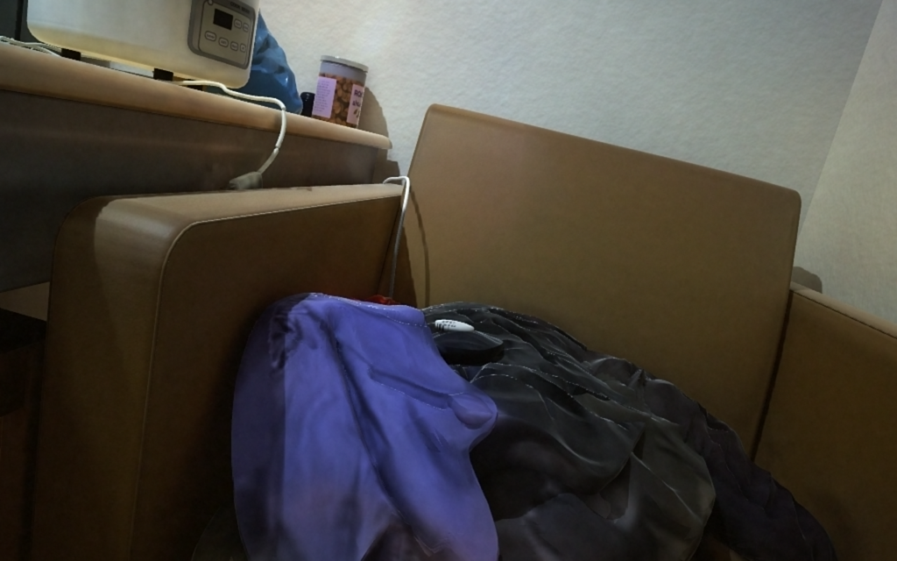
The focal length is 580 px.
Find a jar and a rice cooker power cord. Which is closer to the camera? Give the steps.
Jar: pixel (348, 94), depth ≈ 103.4 cm
Rice cooker power cord: pixel (247, 181), depth ≈ 56.2 cm
Compare the depths: 56.2 < 103.4
Closer: rice cooker power cord
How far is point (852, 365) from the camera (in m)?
0.657
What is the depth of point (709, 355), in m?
0.821
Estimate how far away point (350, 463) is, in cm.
40.4
